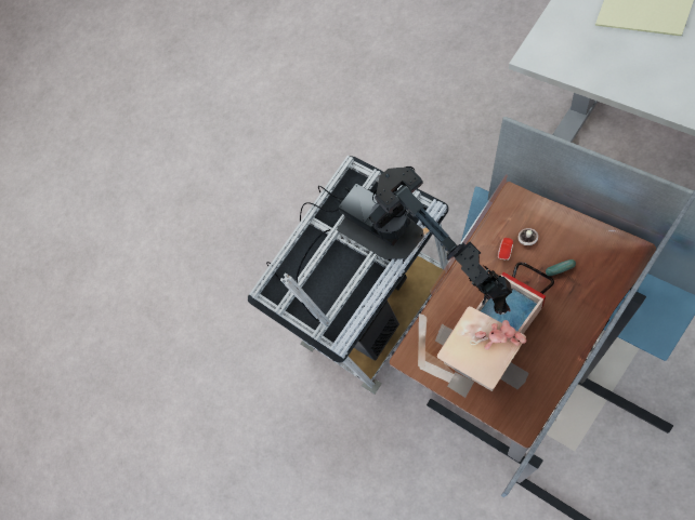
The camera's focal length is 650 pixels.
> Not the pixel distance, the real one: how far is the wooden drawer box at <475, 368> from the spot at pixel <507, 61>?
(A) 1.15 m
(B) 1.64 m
B
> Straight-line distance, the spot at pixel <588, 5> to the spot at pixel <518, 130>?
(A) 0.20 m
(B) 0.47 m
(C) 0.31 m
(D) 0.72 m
B
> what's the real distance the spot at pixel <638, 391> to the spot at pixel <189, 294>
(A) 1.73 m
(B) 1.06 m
A
